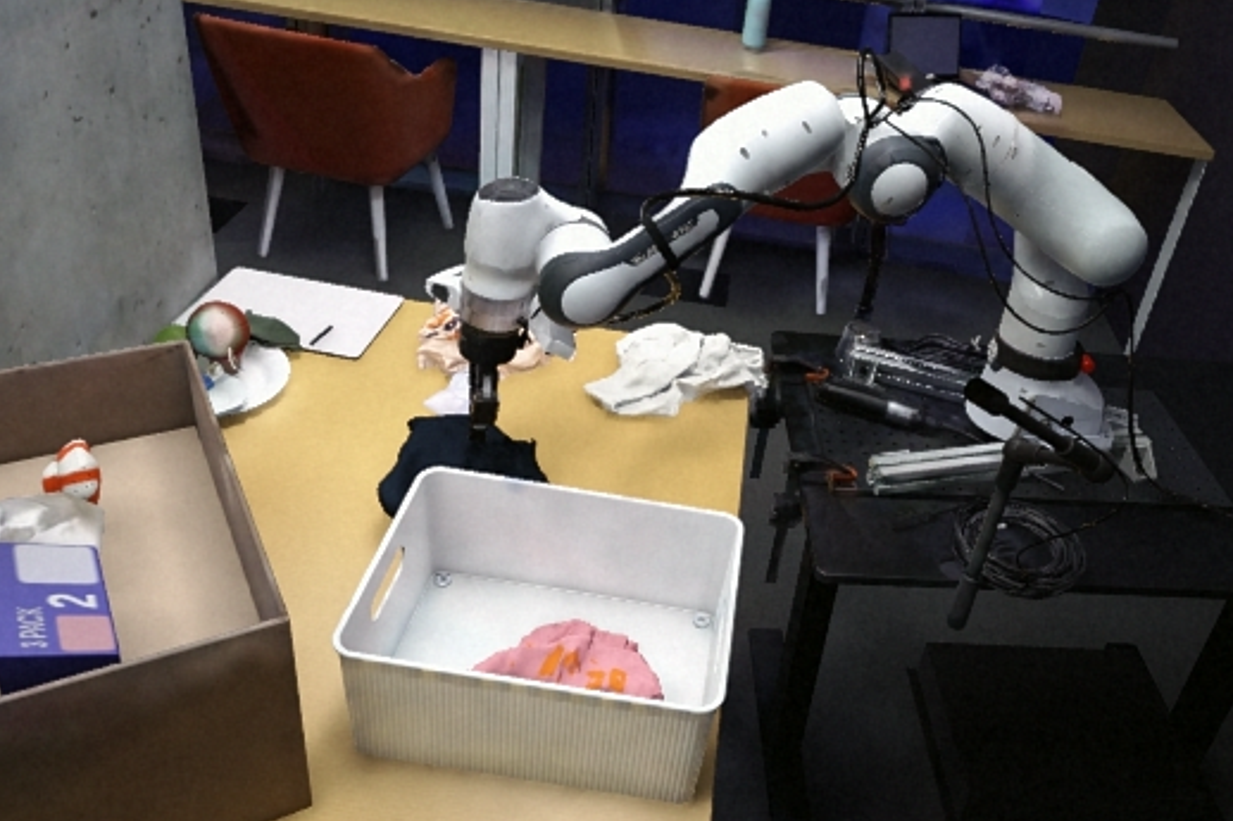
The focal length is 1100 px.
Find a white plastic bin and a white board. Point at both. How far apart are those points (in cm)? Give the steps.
White plastic bin: pixel (612, 558), depth ≈ 133.5 cm
White board: pixel (320, 305), depth ≈ 182.9 cm
Gap across the image ≈ 63.4 cm
Depth gap = 182.9 - 133.5 = 49.4 cm
Straight-line distance = √(gap across the image² + depth gap²) = √(63.4² + 49.4²) = 80.4 cm
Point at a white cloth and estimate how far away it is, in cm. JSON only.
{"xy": [686, 360], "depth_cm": 176.9}
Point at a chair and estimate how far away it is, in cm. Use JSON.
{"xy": [286, 86], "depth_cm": 297.2}
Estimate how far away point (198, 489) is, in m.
1.22
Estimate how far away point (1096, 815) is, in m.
1.99
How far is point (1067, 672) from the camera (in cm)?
220.7
